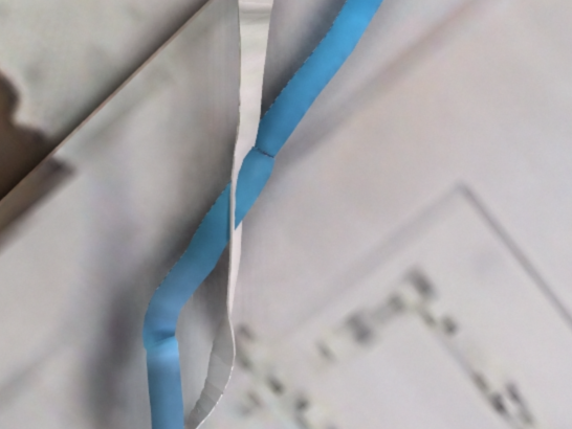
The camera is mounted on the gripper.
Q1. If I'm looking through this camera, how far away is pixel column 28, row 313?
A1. 166 millimeters

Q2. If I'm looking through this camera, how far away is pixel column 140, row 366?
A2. 170 millimeters

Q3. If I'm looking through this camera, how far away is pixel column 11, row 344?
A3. 168 millimeters

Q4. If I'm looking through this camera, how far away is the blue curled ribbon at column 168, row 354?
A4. 160 millimeters

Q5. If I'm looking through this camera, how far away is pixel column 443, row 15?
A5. 157 millimeters

